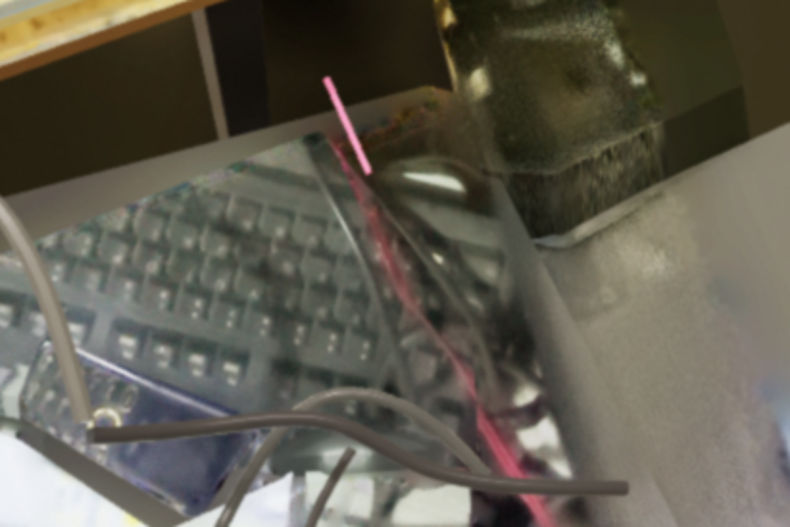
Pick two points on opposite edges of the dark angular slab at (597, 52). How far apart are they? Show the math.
Physical size ≈ 18.3 cm
Edge pixels: (461, 100), (718, 10)
Size in pixels = √((718 − 461)² + (100 − 10)²) = 272 px
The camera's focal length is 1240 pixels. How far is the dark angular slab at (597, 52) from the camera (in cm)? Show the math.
Depth = focal length × physical size ÷ size in pixels = 1240 × 18.3 ÷ 272 = 83.4 cm
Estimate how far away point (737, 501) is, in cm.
79.8
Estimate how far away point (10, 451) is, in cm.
65.2
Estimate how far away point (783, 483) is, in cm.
80.7
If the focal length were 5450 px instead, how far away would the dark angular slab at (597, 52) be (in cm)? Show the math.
Depth = focal length × physical size ÷ size in pixels = 5450 × 18.3 ÷ 272 = 366.7 cm
